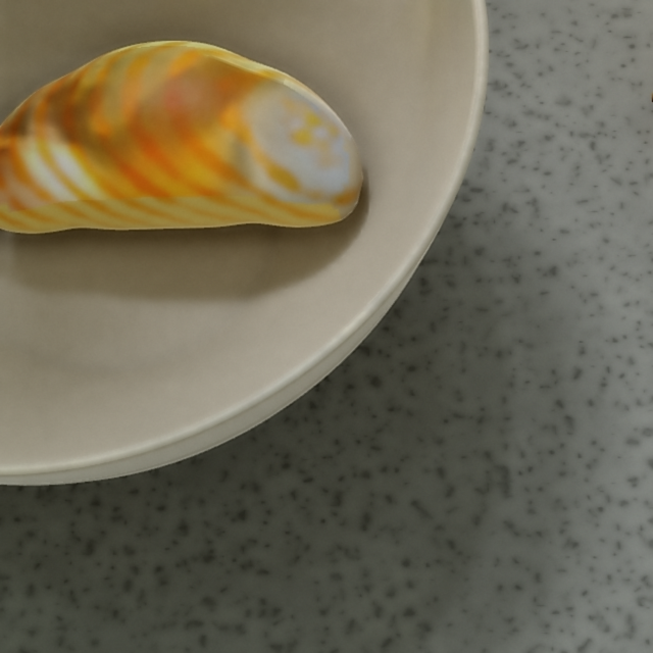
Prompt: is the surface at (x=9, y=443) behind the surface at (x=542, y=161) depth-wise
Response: no

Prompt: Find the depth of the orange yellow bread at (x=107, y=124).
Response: 360 mm

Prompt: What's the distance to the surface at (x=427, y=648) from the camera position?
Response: 356 mm

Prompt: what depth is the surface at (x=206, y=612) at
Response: 362 mm

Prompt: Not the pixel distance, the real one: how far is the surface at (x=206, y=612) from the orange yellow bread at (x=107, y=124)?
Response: 126 mm

